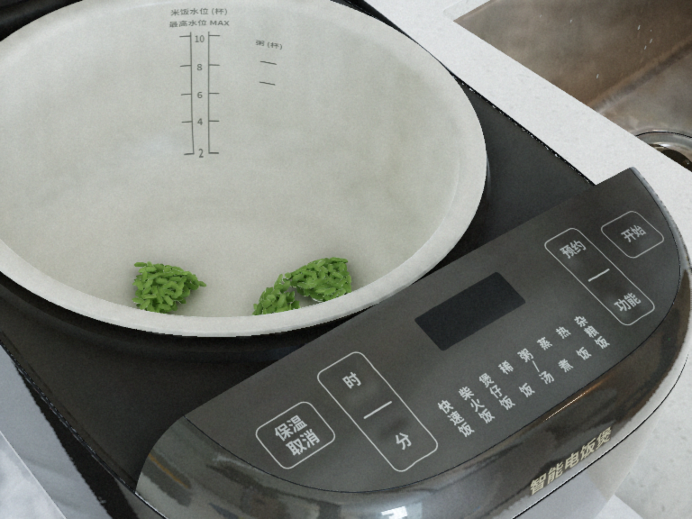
| more distant of the surface at (255, 295) / the surface at (177, 476) | the surface at (255, 295) |
| the surface at (216, 439) z distance from camera | 0.40 m |
| nearer item, the surface at (63, 259) vs the surface at (31, 326) | the surface at (31, 326) |
| the surface at (200, 222) depth | 0.66 m |
